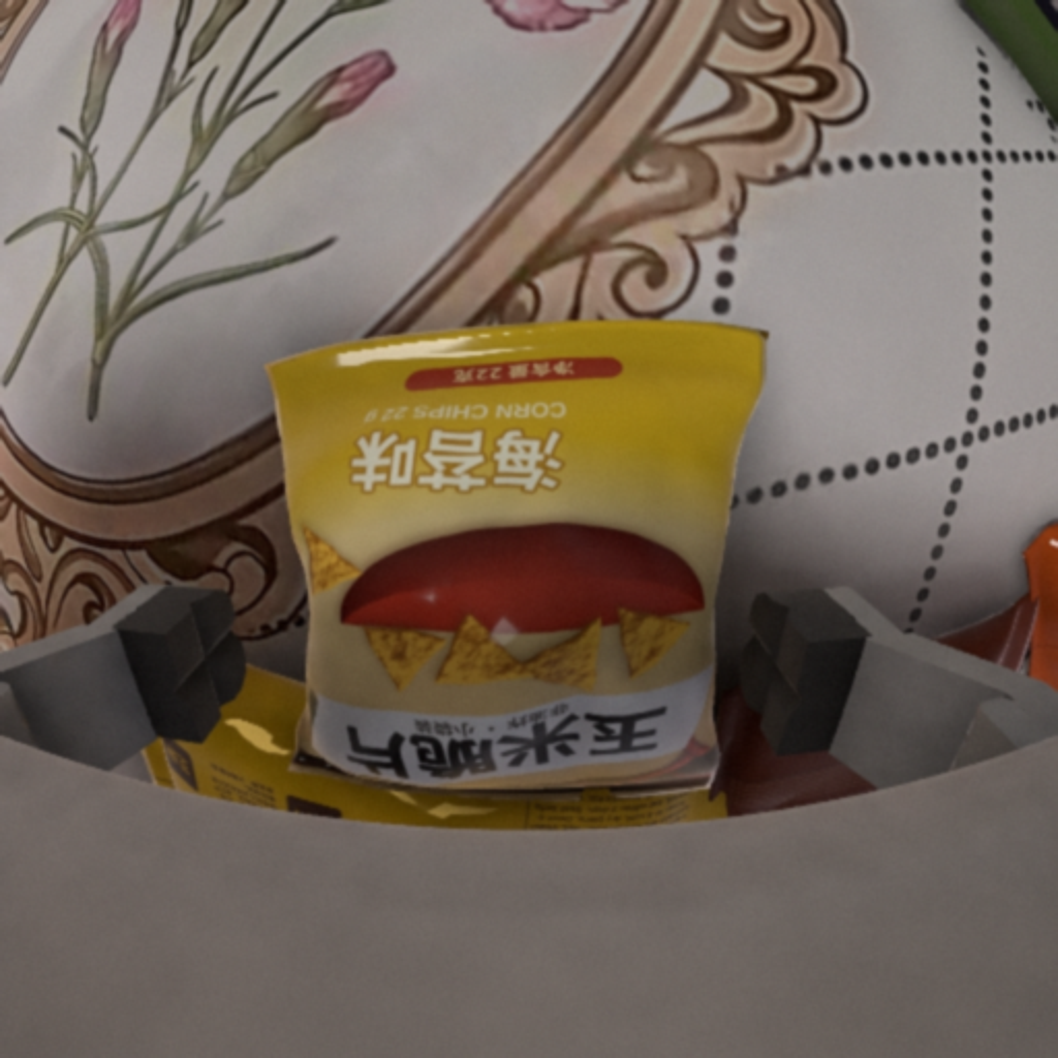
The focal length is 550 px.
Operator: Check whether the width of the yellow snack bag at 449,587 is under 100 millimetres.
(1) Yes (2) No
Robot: (1)
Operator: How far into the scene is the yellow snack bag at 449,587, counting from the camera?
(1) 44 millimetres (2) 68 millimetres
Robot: (2)
